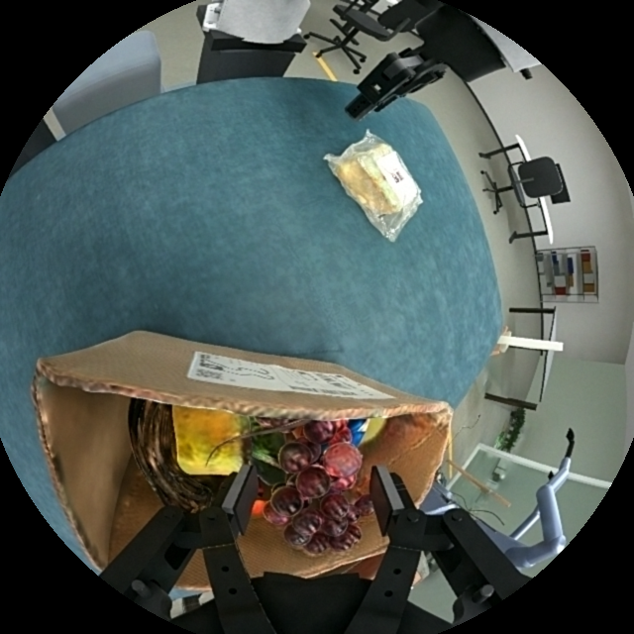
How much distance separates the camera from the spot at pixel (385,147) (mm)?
240mm.

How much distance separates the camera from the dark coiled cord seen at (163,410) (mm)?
178mm.

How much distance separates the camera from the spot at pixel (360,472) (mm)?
196mm.

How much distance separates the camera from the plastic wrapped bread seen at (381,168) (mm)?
237mm.

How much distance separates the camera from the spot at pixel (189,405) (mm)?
64mm.

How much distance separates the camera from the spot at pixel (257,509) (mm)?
142mm.

